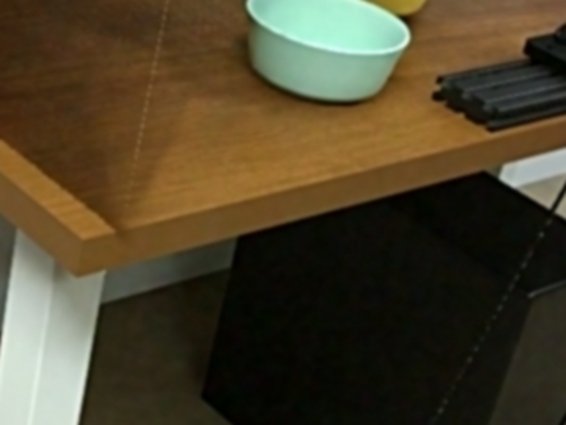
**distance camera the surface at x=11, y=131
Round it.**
92 cm

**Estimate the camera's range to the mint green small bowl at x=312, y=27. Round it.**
113 cm

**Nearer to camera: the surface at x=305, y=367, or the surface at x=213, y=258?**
the surface at x=305, y=367

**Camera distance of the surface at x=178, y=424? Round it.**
192 cm

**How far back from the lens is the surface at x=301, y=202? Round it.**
94 cm

